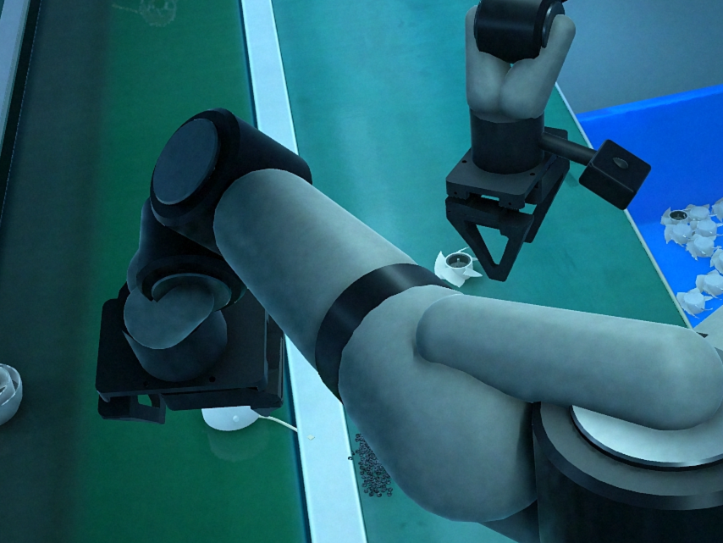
The spot at pixel (515, 455) and the fan blade at (714, 288): distance? No need to be exact. Tell me briefly. Just about 1.15 meters.
Give the range difference of the fan blade at (714, 288) relative to the spot at pixel (431, 506). No need to be exact. Tell me briefly. My estimate is 1.07 meters.
Which is further off, the spot at pixel (544, 308) or the spot at pixel (648, 178)? Tell me briefly. Looks like the spot at pixel (648, 178).
How do the spot at pixel (638, 382) and the spot at pixel (102, 104) compare, which is closer to the camera? Tell me briefly. Looks like the spot at pixel (638, 382).
Work out which of the spot at pixel (515, 455) and the spot at pixel (146, 222) is closer to the camera. Tell me briefly. The spot at pixel (515, 455), I think.
